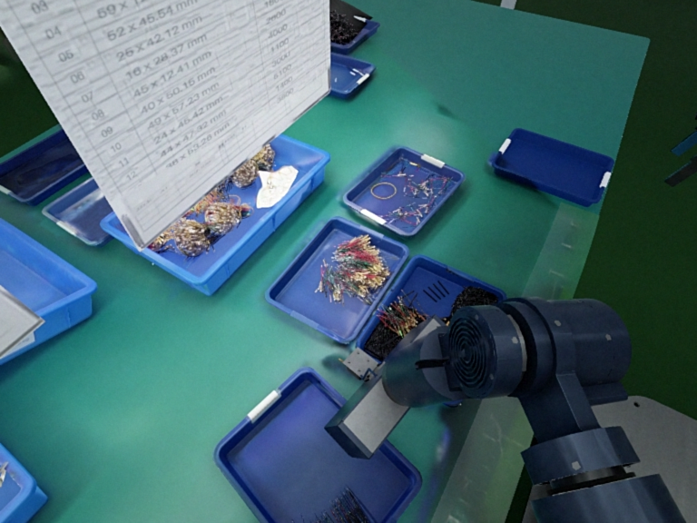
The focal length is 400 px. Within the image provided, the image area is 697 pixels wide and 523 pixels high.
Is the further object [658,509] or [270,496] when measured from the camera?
[270,496]

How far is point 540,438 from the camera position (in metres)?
0.266

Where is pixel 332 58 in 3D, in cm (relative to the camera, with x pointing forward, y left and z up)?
(114.6, 4.6, 58.1)

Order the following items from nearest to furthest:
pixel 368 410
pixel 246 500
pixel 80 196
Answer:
1. pixel 368 410
2. pixel 246 500
3. pixel 80 196

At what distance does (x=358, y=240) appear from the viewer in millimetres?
716

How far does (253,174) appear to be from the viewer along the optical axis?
806 millimetres

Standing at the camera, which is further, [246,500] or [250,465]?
[250,465]

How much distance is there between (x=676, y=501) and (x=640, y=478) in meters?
0.826

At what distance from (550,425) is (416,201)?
592 mm

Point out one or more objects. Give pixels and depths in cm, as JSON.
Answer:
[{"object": "empty tray", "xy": [568, 169], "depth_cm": 86.4}, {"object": "blue tray", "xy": [309, 472], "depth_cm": 50.6}]

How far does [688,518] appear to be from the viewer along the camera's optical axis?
2.491ft

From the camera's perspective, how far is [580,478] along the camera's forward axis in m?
0.225

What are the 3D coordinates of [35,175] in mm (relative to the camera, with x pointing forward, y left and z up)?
(849, 664, 182)

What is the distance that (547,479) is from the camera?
23.0cm

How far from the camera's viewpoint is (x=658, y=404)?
89.0 cm

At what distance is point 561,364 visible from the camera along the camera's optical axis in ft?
0.829

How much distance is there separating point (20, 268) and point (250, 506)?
589 mm

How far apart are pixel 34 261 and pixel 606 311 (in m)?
0.822
